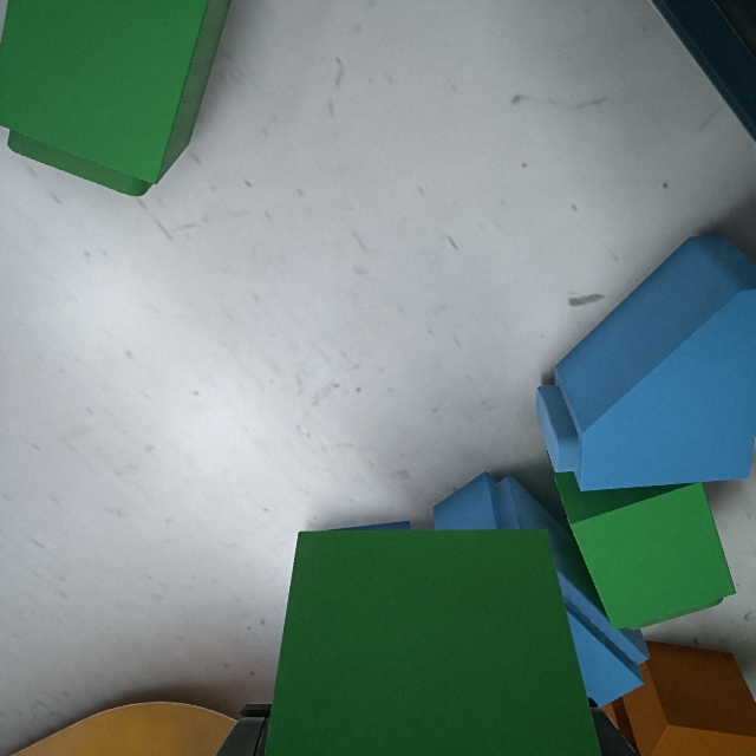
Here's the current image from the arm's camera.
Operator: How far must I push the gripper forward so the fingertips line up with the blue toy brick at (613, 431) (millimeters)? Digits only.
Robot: 91
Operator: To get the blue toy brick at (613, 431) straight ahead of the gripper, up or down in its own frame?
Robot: down
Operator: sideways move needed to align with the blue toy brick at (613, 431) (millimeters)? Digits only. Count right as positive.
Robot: 46
